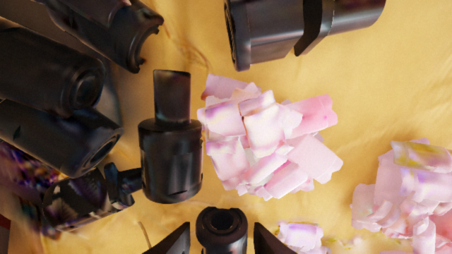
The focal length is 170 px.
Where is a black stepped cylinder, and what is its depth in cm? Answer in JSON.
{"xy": [176, 132], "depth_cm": 6.0}
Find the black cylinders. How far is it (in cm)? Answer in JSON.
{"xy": [34, 88], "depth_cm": 5.4}
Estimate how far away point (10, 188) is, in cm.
8.7
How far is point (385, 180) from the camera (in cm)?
8.4
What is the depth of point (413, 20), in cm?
7.2
